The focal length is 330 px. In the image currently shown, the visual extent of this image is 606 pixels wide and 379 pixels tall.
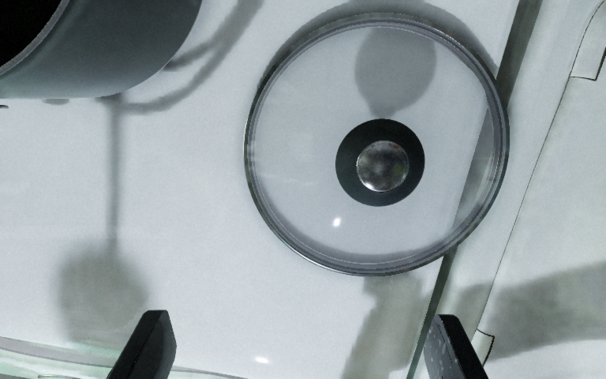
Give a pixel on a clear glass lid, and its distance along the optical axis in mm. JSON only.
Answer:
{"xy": [405, 131], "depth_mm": 190}

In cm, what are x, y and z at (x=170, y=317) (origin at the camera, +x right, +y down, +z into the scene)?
(-11.7, 11.2, 28.9)

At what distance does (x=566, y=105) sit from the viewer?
0.225 meters

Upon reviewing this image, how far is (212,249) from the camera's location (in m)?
0.272

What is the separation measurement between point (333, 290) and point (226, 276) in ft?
0.298

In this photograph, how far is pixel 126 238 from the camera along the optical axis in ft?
0.897

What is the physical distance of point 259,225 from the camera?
266 mm

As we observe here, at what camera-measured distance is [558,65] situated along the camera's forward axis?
223mm

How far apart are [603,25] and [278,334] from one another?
0.325 m

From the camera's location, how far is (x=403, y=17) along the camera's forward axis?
0.706 ft

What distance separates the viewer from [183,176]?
259mm

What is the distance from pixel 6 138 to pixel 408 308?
0.351m

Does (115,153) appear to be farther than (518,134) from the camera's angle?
Yes

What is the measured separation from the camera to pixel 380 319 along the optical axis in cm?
28.1

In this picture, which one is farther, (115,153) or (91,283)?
(91,283)

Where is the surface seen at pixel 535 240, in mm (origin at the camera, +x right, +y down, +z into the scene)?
(176, 38, 248)

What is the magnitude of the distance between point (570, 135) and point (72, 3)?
0.295 metres

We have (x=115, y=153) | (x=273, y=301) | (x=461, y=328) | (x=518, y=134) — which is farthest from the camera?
(x=273, y=301)
